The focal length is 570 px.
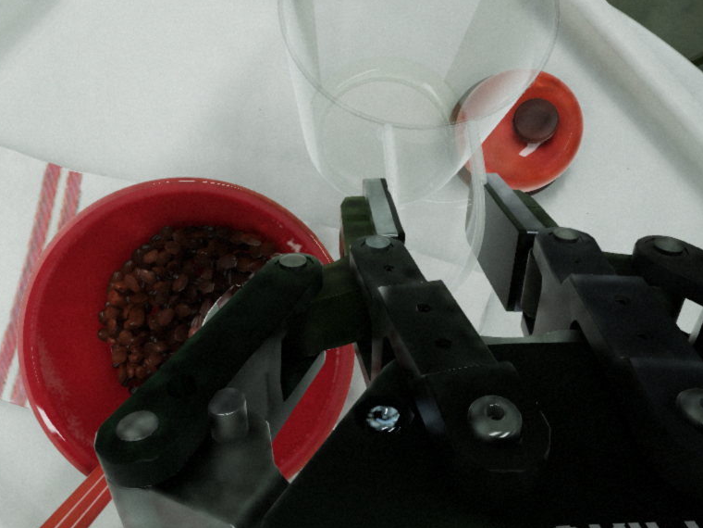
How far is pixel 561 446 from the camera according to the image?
78 mm

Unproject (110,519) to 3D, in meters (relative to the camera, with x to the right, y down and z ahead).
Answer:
(-0.144, 0.153, 0.333)

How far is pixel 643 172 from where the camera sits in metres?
0.344

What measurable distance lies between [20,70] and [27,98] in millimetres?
16

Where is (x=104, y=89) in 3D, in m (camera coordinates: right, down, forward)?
(-0.143, -0.101, 0.321)

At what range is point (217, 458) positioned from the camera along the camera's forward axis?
0.267 feet

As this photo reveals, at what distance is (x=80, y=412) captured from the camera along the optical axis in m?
0.287

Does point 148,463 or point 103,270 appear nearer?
point 148,463

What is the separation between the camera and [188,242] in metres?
0.311

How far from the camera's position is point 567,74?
13.31 inches

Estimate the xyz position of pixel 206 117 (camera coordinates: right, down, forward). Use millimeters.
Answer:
(-84, -85, 326)

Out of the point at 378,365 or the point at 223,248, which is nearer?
the point at 378,365

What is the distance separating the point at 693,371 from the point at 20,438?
35.8cm

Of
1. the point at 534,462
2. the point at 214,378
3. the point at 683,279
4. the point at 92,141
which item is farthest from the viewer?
the point at 92,141

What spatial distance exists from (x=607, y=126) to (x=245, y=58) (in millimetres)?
212

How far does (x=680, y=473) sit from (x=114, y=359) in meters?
0.291

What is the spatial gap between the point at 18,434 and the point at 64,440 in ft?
0.263

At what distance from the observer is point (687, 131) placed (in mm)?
322

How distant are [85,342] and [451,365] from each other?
0.274m

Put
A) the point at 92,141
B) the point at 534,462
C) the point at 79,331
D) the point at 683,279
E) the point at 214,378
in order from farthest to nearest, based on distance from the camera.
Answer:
the point at 92,141, the point at 79,331, the point at 683,279, the point at 214,378, the point at 534,462

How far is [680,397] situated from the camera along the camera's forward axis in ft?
0.241

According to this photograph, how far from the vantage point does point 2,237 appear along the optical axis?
0.317 meters
